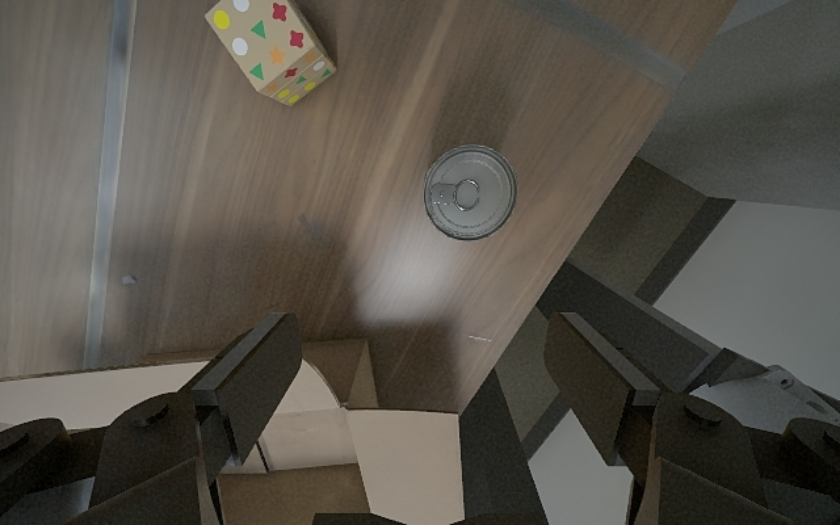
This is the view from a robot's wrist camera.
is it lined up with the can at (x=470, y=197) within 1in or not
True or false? false
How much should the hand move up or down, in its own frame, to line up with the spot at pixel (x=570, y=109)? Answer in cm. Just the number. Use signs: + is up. 10.8
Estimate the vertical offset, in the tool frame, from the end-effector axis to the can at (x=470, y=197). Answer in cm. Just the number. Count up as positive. 3.6
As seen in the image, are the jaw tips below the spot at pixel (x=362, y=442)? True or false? false
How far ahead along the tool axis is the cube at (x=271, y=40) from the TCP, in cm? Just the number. 15.7
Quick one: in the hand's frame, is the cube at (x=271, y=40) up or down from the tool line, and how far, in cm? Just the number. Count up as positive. 14.4
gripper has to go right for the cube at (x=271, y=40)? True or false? false
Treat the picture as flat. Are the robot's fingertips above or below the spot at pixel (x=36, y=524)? above
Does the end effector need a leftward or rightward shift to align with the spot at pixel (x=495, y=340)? right
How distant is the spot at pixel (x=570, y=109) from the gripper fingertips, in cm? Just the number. 27.5
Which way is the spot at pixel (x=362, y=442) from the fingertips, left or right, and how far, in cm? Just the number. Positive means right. -5.4
